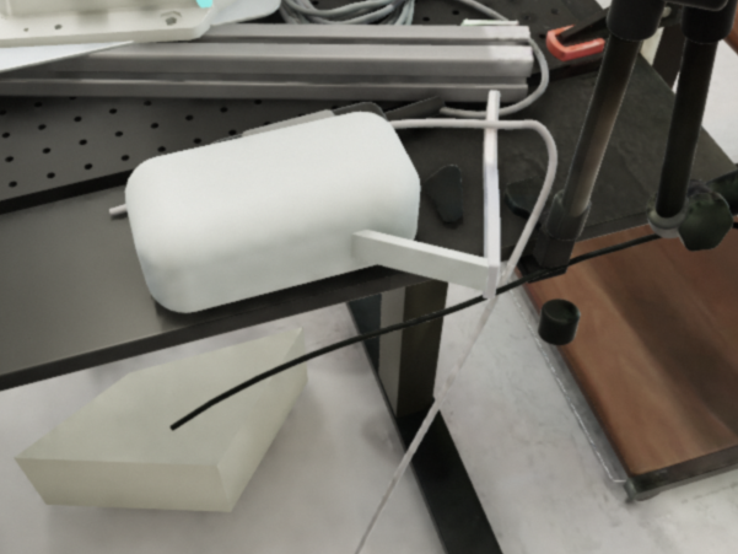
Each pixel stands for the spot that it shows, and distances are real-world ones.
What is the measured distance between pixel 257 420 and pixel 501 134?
68.2cm

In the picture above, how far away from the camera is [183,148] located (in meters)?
0.596

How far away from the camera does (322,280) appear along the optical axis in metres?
0.543

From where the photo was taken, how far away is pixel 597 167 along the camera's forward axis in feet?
1.633

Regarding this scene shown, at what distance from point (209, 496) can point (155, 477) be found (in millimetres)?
86

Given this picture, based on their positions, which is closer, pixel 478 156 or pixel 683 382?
pixel 478 156

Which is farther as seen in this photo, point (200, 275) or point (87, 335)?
point (87, 335)

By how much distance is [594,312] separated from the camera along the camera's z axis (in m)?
1.378

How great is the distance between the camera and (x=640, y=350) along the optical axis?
133.6 cm

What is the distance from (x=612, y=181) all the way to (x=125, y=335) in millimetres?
339

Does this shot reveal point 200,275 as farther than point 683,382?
No

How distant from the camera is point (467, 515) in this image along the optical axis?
3.897 ft

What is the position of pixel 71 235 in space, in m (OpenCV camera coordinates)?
(-0.196, -0.028, 0.563)

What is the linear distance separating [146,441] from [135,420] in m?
0.036

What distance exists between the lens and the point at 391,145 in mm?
507

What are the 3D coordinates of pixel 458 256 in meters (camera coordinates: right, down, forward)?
(0.050, -0.012, 0.484)

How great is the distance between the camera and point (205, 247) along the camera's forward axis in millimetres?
470

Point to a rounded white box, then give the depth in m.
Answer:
[238, 248], 0.477 m
